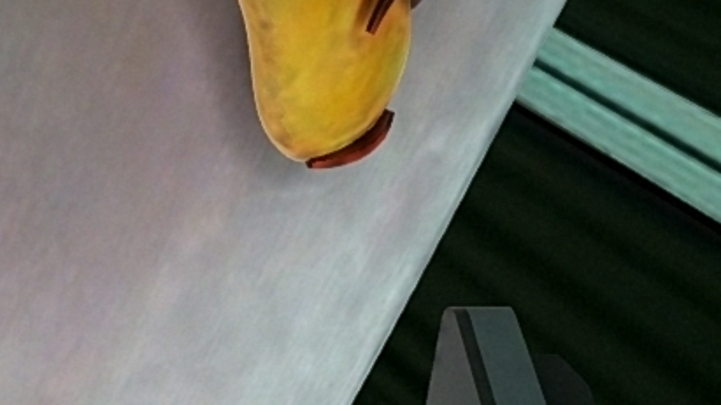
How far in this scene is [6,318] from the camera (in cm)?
31.1

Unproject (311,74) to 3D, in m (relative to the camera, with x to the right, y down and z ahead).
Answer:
(-0.012, -0.029, 0.298)

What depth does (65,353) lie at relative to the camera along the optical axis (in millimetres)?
332

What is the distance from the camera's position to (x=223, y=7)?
1.012 ft

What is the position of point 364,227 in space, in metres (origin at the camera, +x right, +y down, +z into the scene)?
(0.001, 0.008, 0.393)

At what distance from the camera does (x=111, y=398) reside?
0.355 metres

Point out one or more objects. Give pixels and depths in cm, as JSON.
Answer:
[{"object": "yellow rubber chicken", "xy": [307, 71], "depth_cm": 29.7}]

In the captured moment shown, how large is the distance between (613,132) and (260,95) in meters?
0.483

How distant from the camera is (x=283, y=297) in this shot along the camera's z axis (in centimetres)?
38.4

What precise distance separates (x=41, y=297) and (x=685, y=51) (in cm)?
52.5

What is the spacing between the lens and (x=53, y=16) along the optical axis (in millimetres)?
275

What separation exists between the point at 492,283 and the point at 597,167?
0.299ft

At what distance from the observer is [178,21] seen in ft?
0.987

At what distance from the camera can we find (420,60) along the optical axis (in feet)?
1.214
